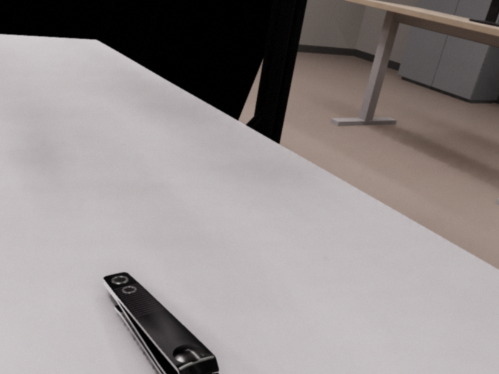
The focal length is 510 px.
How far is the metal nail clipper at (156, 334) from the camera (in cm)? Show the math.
True size: about 1.2 cm
Endpoints: (141, 346), (177, 319)
Size in the image = sqrt((177 - 141)^2 + (346 - 319)^2) = 45 px
Distance from the camera = focal length * true size / size in the image = 510 * 1.2 / 45 = 13.6 cm
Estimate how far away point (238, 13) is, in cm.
153.1
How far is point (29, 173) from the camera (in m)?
0.234
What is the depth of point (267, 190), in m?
0.260
